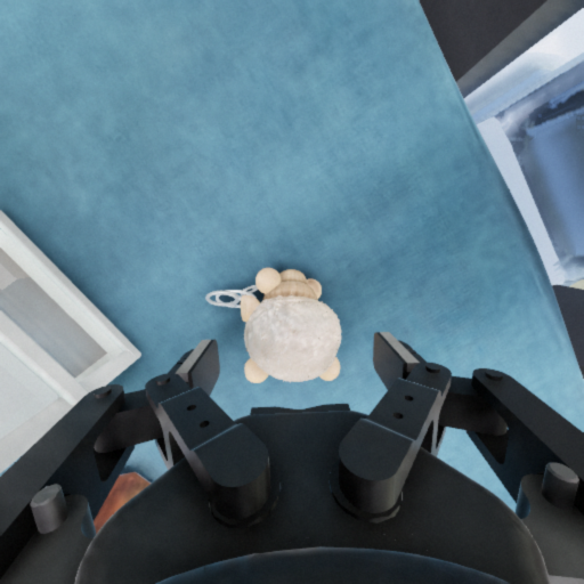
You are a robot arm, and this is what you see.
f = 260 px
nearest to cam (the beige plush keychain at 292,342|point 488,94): beige plush keychain at 292,342
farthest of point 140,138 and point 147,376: point 147,376
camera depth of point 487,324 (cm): 21
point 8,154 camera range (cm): 18
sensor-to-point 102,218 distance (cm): 19
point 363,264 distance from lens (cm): 20
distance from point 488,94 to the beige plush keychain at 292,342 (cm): 64
